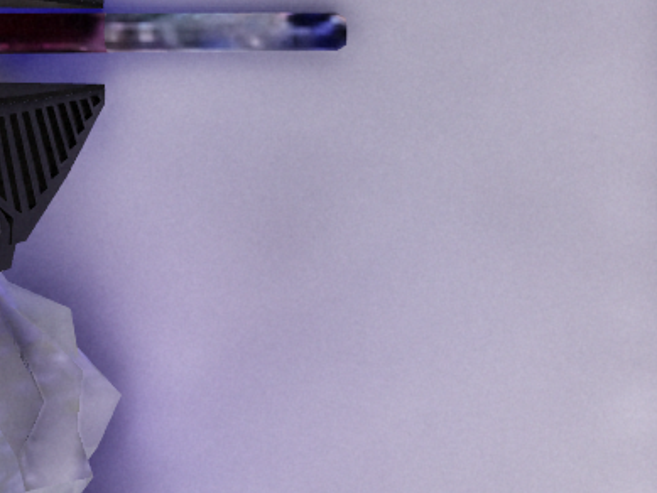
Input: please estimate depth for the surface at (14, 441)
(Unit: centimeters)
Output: 21.0 cm.
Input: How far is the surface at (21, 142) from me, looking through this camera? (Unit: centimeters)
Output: 17.4 cm.
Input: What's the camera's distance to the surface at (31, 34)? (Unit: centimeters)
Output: 20.2 cm.
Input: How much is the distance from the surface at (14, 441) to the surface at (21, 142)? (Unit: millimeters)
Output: 69 mm.
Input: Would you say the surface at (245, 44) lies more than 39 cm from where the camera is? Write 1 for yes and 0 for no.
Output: 0
